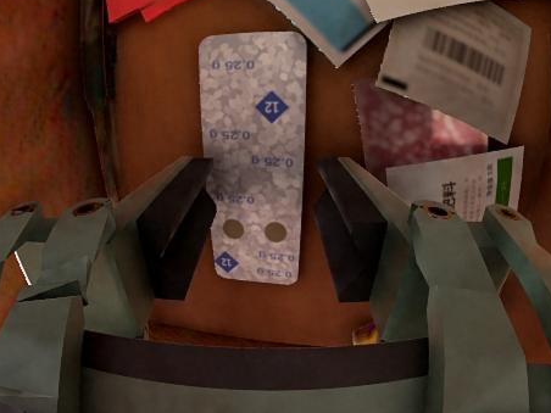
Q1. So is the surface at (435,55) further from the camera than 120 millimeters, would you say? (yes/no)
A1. no

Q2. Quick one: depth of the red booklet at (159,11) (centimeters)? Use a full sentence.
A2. Measured from the camera, the red booklet at (159,11) is 8.9 centimeters away.

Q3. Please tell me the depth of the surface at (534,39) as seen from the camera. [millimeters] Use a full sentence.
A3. The surface at (534,39) is at a depth of 71 millimeters.

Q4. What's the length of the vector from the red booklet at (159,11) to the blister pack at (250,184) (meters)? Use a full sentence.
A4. Taking depth into account, the red booklet at (159,11) and the blister pack at (250,184) are 0.081 meters apart.

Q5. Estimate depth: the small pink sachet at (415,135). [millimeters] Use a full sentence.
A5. In camera coordinates, the small pink sachet at (415,135) has a depth of 96 millimeters.

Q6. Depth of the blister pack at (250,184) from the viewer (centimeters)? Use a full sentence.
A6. The blister pack at (250,184) appears at a camera distance of 11.3 centimeters.

